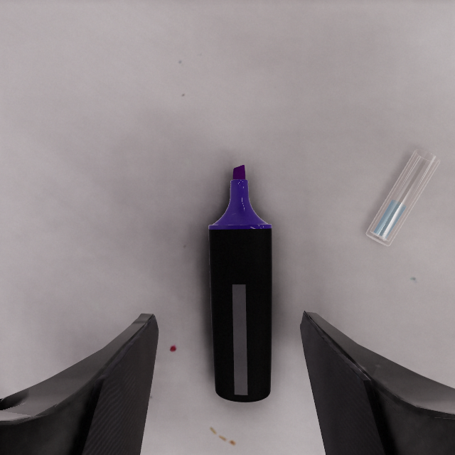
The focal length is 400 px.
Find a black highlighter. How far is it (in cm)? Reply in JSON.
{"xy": [244, 348], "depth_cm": 16.7}
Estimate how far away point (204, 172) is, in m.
0.185
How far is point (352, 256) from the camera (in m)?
0.175
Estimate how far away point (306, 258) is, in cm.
17.8
